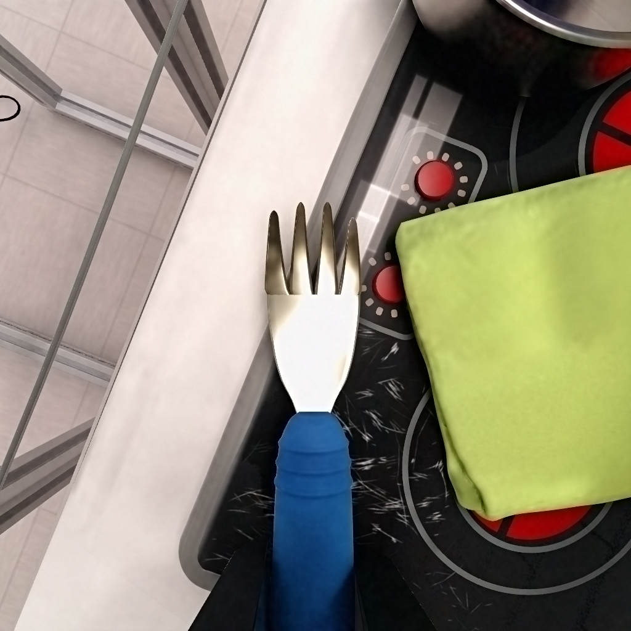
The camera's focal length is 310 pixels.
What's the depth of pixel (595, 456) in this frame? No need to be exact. ~10 cm
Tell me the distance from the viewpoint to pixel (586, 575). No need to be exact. ~11 cm
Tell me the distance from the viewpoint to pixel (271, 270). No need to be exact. ~8 cm
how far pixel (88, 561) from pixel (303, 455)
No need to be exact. ~10 cm
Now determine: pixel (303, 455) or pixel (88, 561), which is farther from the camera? Pixel (88, 561)
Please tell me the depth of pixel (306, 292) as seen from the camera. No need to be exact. ~8 cm
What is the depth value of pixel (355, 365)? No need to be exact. ~10 cm
